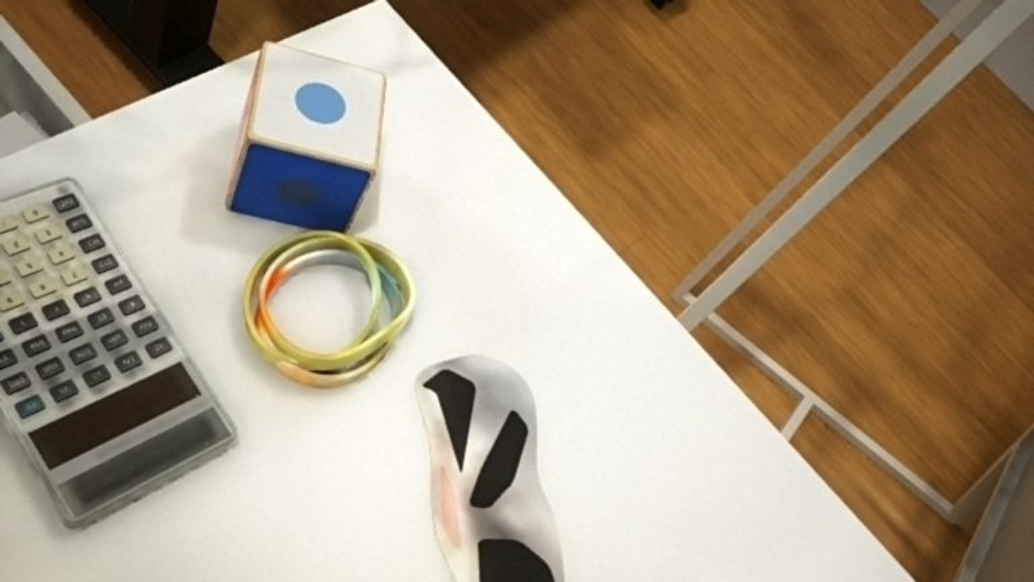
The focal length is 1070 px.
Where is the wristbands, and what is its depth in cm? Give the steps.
Position in the image: (341, 253)
Endpoints: (256, 263), (390, 346)
Apparent size = sqrt((390 - 256)^2 + (346 - 263)^2) = 158 px
True size ≈ 6.8 cm
Depth = focal length * true size / apparent size = 1070 * 6.8 / 158 = 46.1 cm
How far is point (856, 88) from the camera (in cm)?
200.6
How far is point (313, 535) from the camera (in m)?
0.425
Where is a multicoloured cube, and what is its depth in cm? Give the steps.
Position in the image: (288, 174)
Endpoints: (290, 224), (328, 58)
Apparent size = sqrt((328 - 290)^2 + (224 - 58)^2) = 170 px
True size ≈ 7.6 cm
Depth = focal length * true size / apparent size = 1070 * 7.6 / 170 = 47.8 cm
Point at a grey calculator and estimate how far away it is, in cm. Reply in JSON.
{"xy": [65, 315], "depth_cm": 41.9}
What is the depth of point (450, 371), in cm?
48.3
